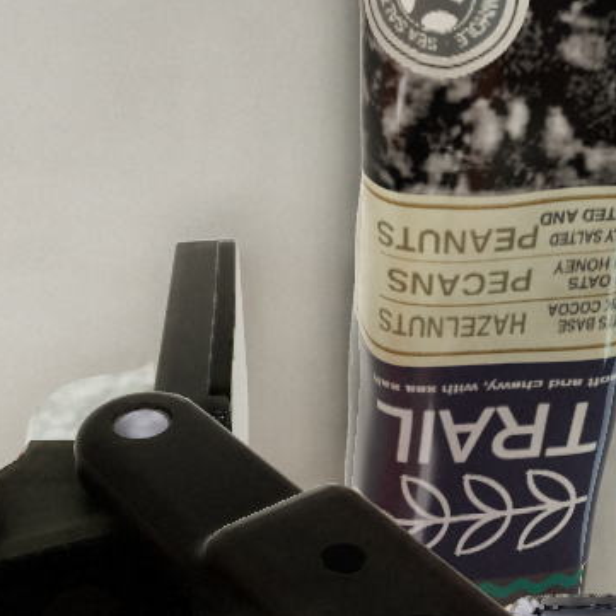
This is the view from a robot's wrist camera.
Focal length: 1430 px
Order pixel (456, 557) and pixel (384, 258) by distance to the camera: which is closest? Answer: Pretty sure it's pixel (384, 258).
From this vantage point, how far off is pixel (534, 434)? Use inches. Answer: Maybe 7.1 in.
Find the real distance, not the image one, between pixel (456, 557) and pixel (565, 231). Use inches. Answer: Roughly 2.0 in.
Has pixel (565, 231) got more than 10 in of space between it and the camera? Yes or no? Answer: no
Give me the depth of pixel (541, 128). Use inches. Answer: Roughly 6.1 in from the viewpoint.
Depth to pixel (53, 302), please. Use inches. Answer: It's about 7.4 in away.
quick q: pixel (313, 215) under 3 in from the cam? Yes or no? Answer: no
